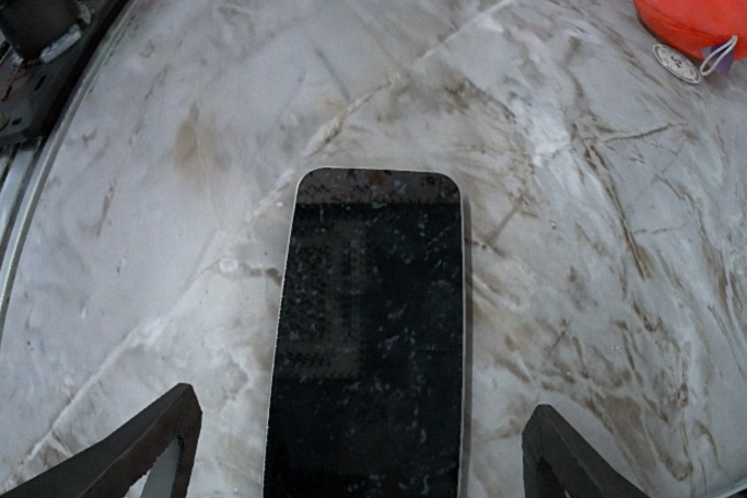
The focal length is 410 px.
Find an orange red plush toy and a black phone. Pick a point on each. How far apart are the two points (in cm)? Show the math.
Orange red plush toy: pixel (687, 16), depth ≈ 19.6 cm
Black phone: pixel (334, 388), depth ≈ 14.3 cm
Offset across the image ≈ 33.5 cm
Depth offset = 19.6 - 14.3 = 5.3 cm
Straight-line distance = √(offset across the image² + depth offset²) = √(33.5² + 5.3²) = 33.9 cm
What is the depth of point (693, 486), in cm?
12.9
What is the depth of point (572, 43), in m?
0.232
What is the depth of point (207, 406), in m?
0.148
